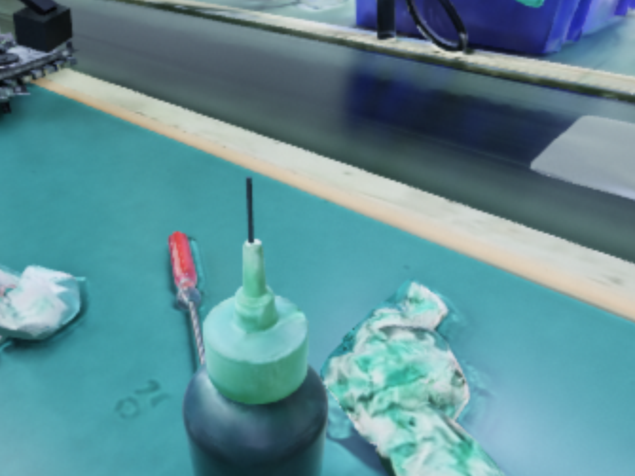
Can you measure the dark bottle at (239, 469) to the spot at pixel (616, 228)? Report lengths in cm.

31 centimetres

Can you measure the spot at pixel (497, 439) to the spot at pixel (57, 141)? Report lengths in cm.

37 centimetres

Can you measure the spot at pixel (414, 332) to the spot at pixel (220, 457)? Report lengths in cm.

12 centimetres

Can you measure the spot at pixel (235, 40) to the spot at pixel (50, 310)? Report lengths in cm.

59 centimetres

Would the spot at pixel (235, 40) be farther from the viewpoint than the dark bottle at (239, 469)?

yes

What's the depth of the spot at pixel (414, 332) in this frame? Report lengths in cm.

20 centimetres

